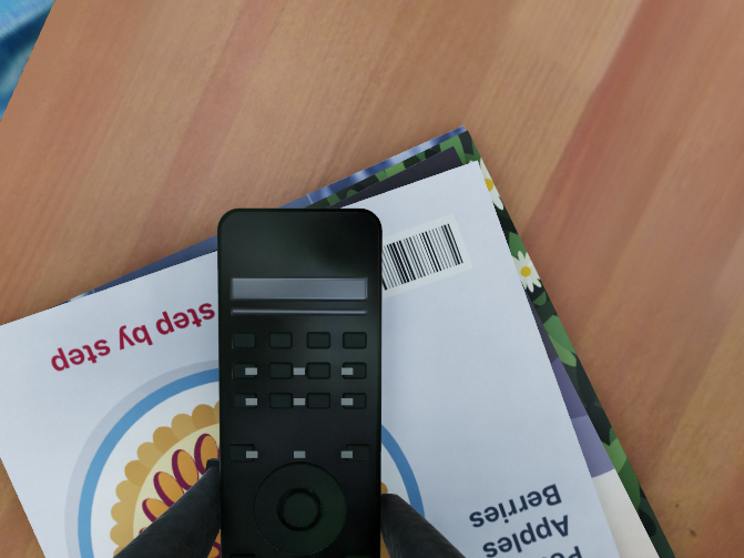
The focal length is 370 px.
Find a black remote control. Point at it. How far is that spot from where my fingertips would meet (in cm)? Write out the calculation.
Where the fingertips would meet: at (303, 508), depth ≈ 10.6 cm
Black remote control: at (283, 442), depth ≈ 9.5 cm
Forward = object depth - fingertip depth = 9.5 - 10.6 = -1.1 cm
Right of the fingertips ≈ -0.4 cm
Down from the fingertips ≈ -2.3 cm
Distance = sqrt(forward^2 + right^2 + down^2) = sqrt((-1.1)^2 + (-0.4)^2 + (-2.3)^2) = 2.6 cm
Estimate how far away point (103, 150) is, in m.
0.155
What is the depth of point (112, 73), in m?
0.154
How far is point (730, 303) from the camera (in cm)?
16.2
